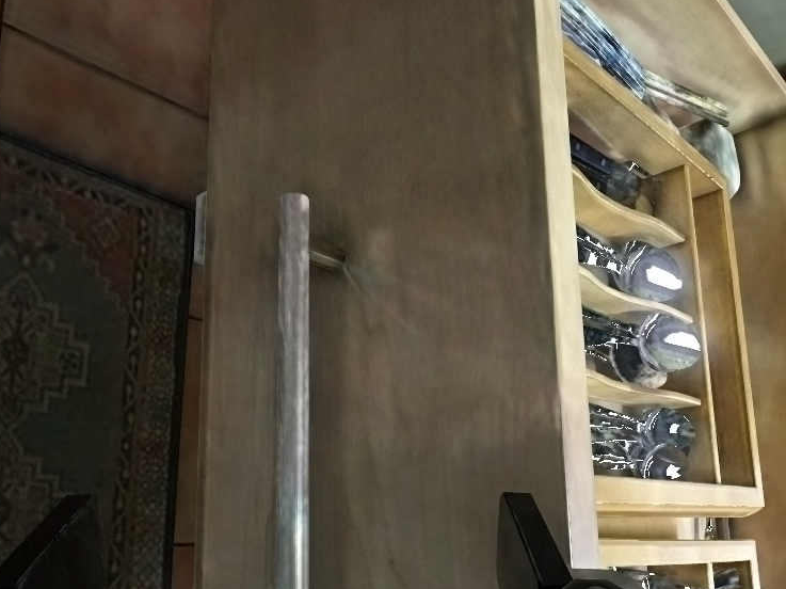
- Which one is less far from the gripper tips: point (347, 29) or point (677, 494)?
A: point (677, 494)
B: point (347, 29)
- B
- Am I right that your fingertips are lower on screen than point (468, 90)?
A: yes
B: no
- A
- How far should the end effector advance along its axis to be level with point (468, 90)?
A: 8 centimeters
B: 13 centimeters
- B
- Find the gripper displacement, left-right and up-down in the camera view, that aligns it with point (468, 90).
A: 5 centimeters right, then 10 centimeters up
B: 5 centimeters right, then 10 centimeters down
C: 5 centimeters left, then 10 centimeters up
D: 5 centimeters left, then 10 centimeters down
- A
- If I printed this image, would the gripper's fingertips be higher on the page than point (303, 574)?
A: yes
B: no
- A
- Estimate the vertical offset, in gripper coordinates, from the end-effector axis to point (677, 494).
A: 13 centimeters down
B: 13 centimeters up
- A
